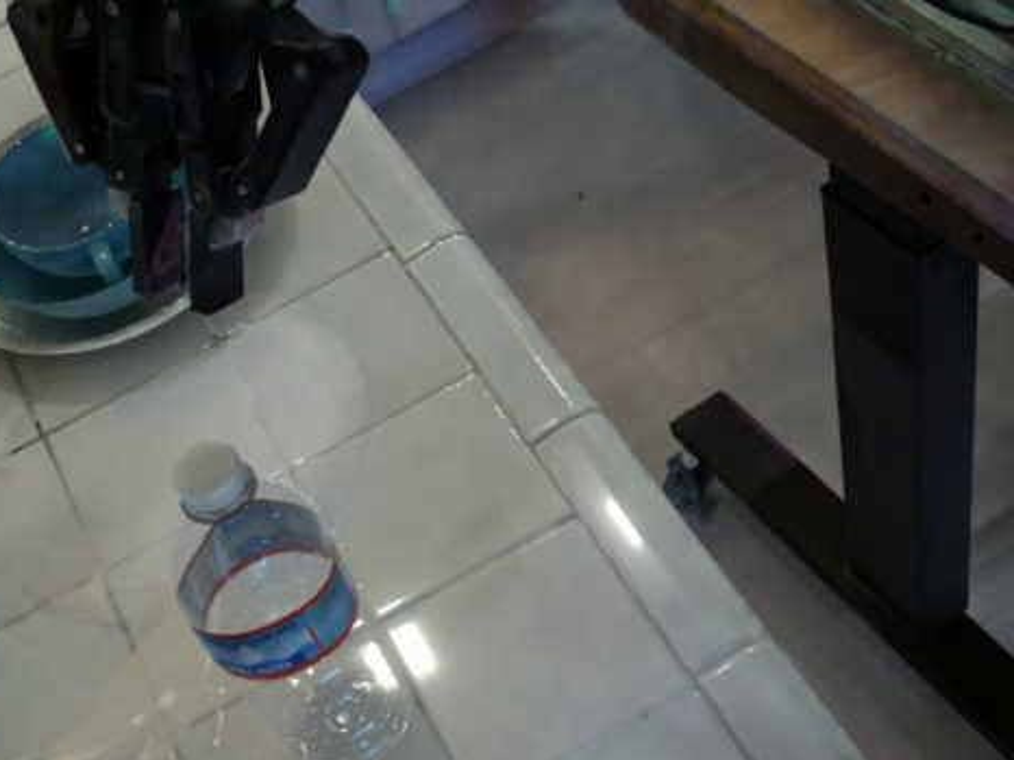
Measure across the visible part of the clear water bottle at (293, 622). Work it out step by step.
Actual size ≈ 6.5 cm
Edge pixels: (224, 671), (354, 581)
Size in pixels = √((354 - 224)² + (671 - 581)²) = 158 px
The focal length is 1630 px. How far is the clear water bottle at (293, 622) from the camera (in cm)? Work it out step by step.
Distance = focal length · actual size / size in pixels = 1630 · 6.5 / 158 = 67.1 cm
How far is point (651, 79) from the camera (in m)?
2.277
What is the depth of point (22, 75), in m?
1.128
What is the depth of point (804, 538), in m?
1.690
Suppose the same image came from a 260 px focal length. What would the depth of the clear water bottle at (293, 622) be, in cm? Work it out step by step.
Distance = focal length · actual size / size in pixels = 260 · 6.5 / 158 = 10.7 cm
